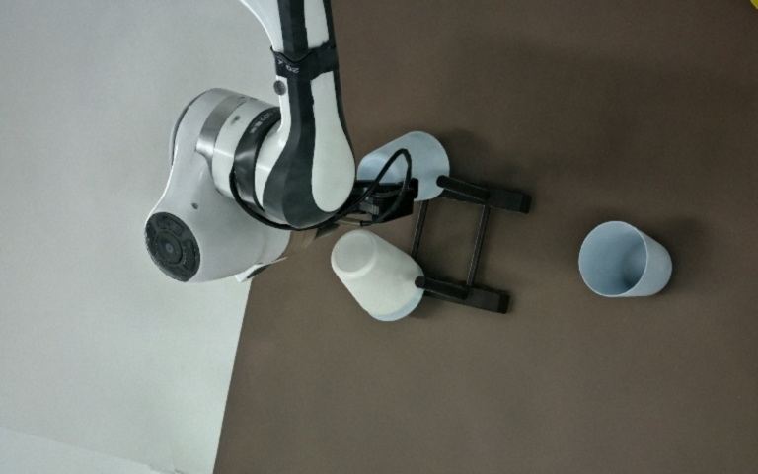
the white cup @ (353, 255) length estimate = 0.10 m
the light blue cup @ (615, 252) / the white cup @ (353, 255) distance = 0.27 m
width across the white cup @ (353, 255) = 0.07 m
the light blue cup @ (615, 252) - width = 0.10 m
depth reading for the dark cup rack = 2.10 m
